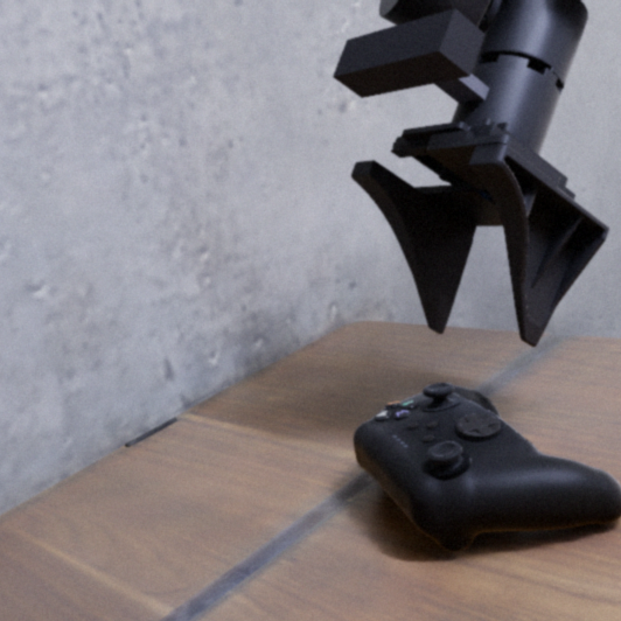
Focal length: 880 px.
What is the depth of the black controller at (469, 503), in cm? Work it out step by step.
True size: about 7.2 cm
Endpoints: (442, 547), (515, 430)
Apparent size = sqrt((515 - 442)^2 + (547 - 430)^2) = 138 px
Distance from the camera = focal length * true size / apparent size = 880 * 7.2 / 138 = 45.9 cm
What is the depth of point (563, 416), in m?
0.555
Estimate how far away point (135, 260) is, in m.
0.695
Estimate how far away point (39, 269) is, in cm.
64.5
